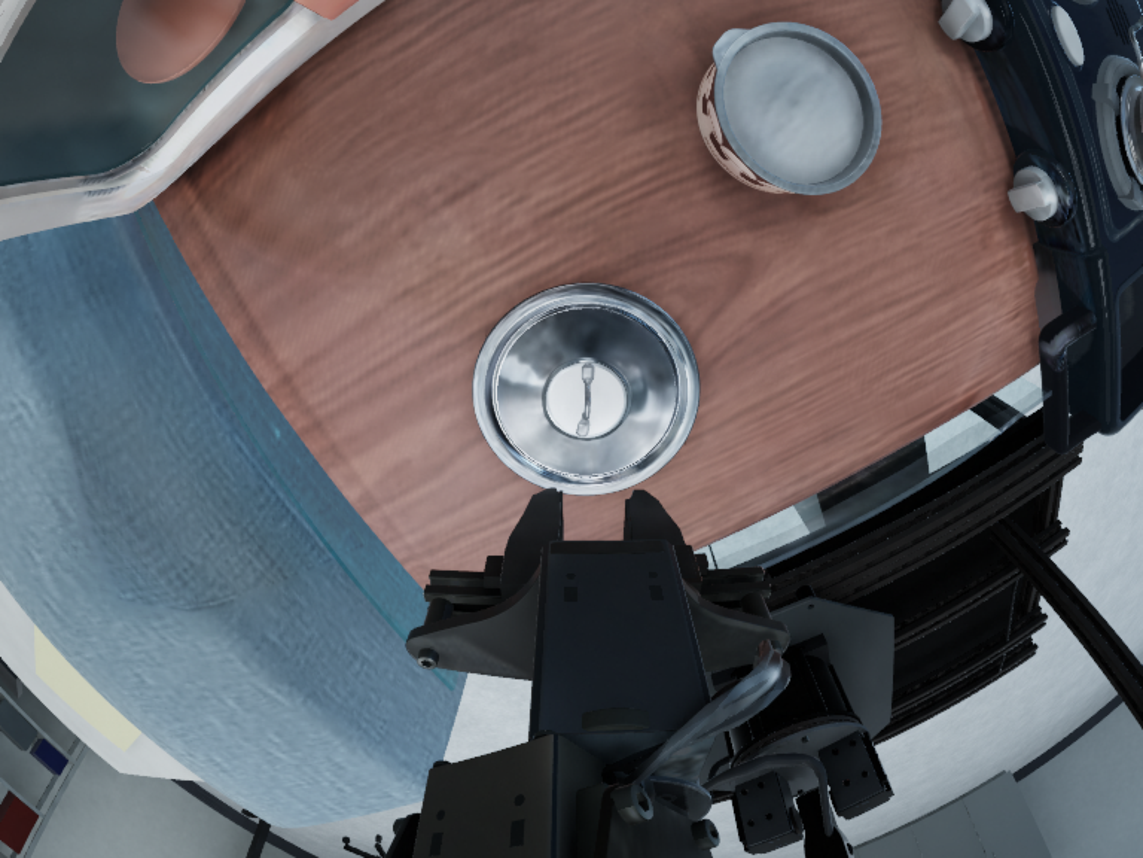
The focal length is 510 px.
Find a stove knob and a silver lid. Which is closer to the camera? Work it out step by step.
Stove knob: pixel (1039, 194), depth ~ 14.5 cm
Silver lid: pixel (627, 386), depth ~ 21.4 cm
Depths: 14.5 < 21.4
Closer: stove knob
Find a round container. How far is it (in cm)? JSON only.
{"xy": [774, 73], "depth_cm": 14.2}
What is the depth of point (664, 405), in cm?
22.1
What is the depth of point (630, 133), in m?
0.175
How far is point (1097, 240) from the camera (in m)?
0.138
